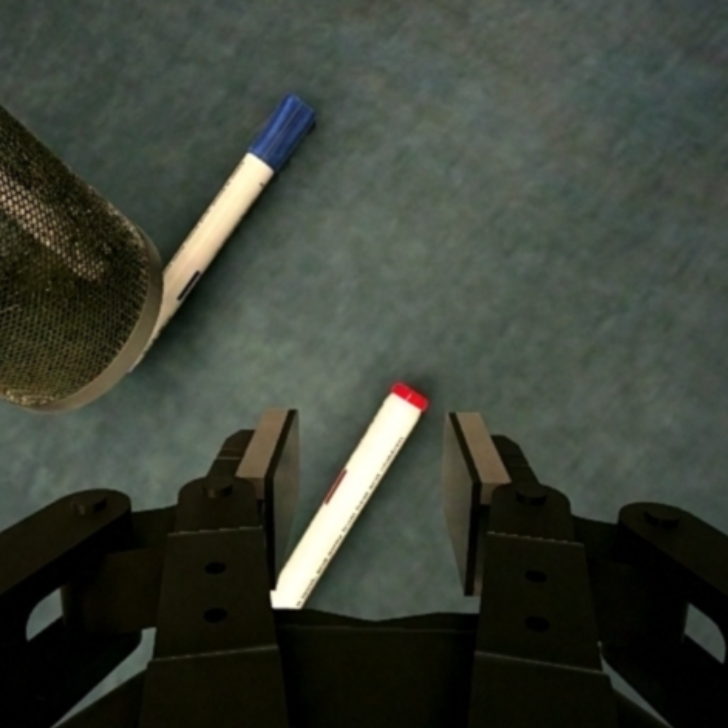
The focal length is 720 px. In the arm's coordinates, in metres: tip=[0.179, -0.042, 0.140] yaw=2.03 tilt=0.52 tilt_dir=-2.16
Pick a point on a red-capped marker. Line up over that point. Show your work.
Red-capped marker: at (305, 558)
Going straight down, the gripper lands at: (465, 471)
Gap right in the picture ≈ -0.061 m
Gap up in the picture ≈ -0.036 m
Picture right, in the arm's axes = (cos(yaw), sin(yaw)) = (cos(2.03), sin(2.03)) = (-0.443, 0.896)
Picture up, in the arm's axes = (-sin(yaw), cos(yaw)) = (-0.896, -0.443)
Move = gap right × picture right + gap up × picture up = -0.061 × (-0.443, 0.896) + (-0.036) × (-0.896, -0.443) = (0.059, -0.039) m
Goal = tip + move = (0.179, -0.042) + (0.059, -0.039) = (0.238, -0.081) m
Length of the move = √(0.059² + (-0.039)²) = 0.071 m
Already lined up (within 0.02 m)? 0.071 ≥ 0.02, so no
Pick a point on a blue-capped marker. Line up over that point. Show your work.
Blue-capped marker: at (195, 248)
Going straight down, the gripper lands at: (465, 471)
Gap right in the picture ≈ -0.118 m
Gap up in the picture ≈ 0.096 m
Picture right, in the arm's axes = (cos(yaw), sin(yaw)) = (cos(2.03), sin(2.03)) = (-0.443, 0.896)
Picture up, in the arm's axes = (-sin(yaw), cos(yaw)) = (-0.896, -0.443)
Move = gap right × picture right + gap up × picture up = -0.118 × (-0.443, 0.896) + 0.096 × (-0.896, -0.443) = (-0.034, -0.148) m
Goal = tip + move = (0.179, -0.042) + (-0.034, -0.148) = (0.145, -0.190) m
Length of the move = √((-0.034)² + (-0.148)²) = 0.152 m
Already lined up (within 0.02 m)? 0.152 ≥ 0.02, so no
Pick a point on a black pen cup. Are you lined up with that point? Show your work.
Black pen cup: at (98, 348)
Going straight down, the gripper lands at: (465, 471)
Gap right in the picture ≈ -0.110 m
Gap up in the picture ≈ 0.038 m
Picture right, in the arm's axes = (cos(yaw), sin(yaw)) = (cos(2.03), sin(2.03)) = (-0.443, 0.896)
Picture up, in the arm's axes = (-sin(yaw), cos(yaw)) = (-0.896, -0.443)
Move = gap right × picture right + gap up × picture up = -0.110 × (-0.443, 0.896) + 0.038 × (-0.896, -0.443) = (0.015, -0.115) m
Goal = tip + move = (0.179, -0.042) + (0.015, -0.115) = (0.194, -0.157) m
Length of the move = √(0.015² + (-0.115)²) = 0.116 m
Lined up (within 0.02 m)? 0.116 ≥ 0.02, so no
